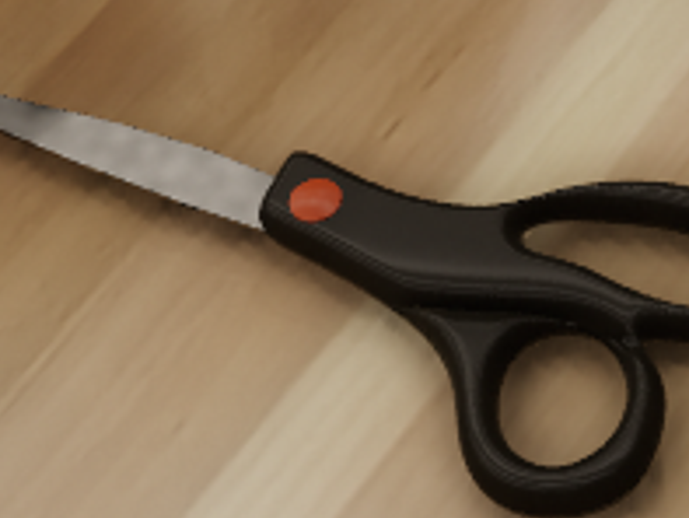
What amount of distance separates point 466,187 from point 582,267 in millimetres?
43

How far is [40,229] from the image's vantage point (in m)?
0.557

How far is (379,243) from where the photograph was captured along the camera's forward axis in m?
0.522

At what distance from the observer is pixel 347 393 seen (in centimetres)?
51.6

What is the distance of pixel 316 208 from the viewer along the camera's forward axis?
528 mm

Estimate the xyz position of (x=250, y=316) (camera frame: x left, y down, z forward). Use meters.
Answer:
(0.020, 0.012, 0.532)

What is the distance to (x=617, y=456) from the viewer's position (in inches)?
18.92

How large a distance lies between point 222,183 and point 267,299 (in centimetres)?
2.9

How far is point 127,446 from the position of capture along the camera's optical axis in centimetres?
51.8

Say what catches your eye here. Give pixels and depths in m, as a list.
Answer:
- black scissors [456,292]: 0.513 m

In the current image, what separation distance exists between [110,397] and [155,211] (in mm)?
48

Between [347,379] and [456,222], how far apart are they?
0.129 ft

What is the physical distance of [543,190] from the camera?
1.766 ft

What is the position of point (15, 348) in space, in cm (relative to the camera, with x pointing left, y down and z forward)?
(6.9, 1.9, 53.8)

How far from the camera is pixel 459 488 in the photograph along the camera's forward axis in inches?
19.59
